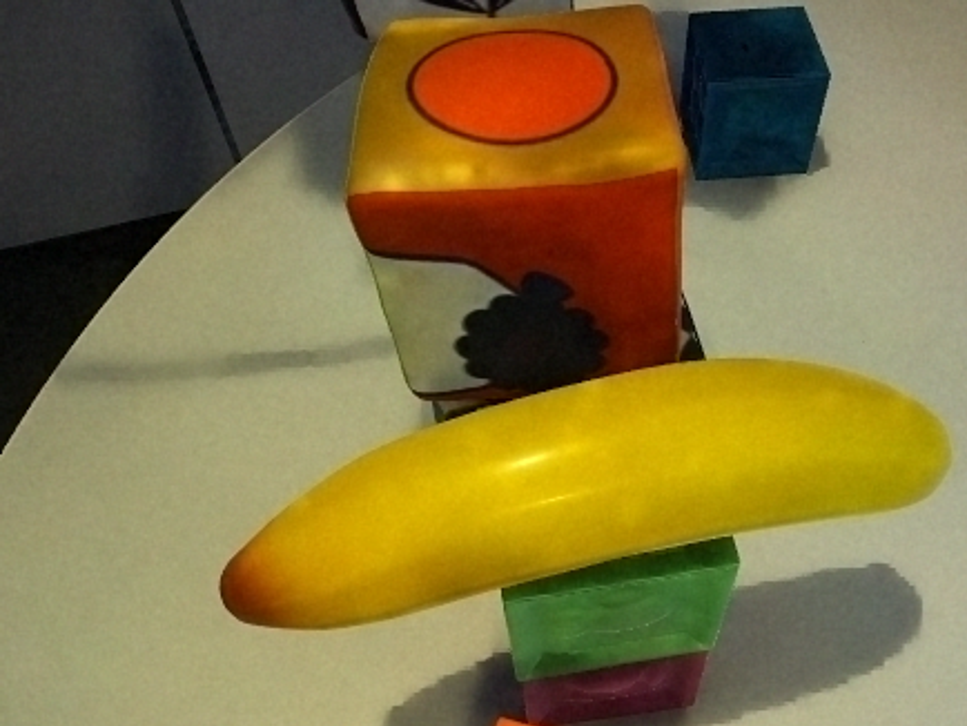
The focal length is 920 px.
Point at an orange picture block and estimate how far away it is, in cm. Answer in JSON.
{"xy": [522, 123], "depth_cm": 21.4}
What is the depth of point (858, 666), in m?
0.30
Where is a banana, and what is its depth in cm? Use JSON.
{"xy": [618, 459], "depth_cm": 17.9}
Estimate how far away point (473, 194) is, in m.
0.20
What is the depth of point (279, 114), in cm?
143.6
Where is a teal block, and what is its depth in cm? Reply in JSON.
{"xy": [745, 59], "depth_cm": 40.7}
